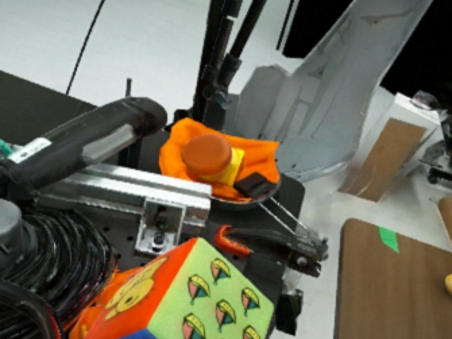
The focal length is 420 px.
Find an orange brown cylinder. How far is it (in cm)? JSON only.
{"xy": [200, 157], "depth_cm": 48.3}
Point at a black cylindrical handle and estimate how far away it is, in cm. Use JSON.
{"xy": [47, 153], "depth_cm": 35.7}
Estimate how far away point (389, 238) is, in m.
0.565
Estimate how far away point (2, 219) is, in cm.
28.5
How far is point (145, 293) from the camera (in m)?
0.249
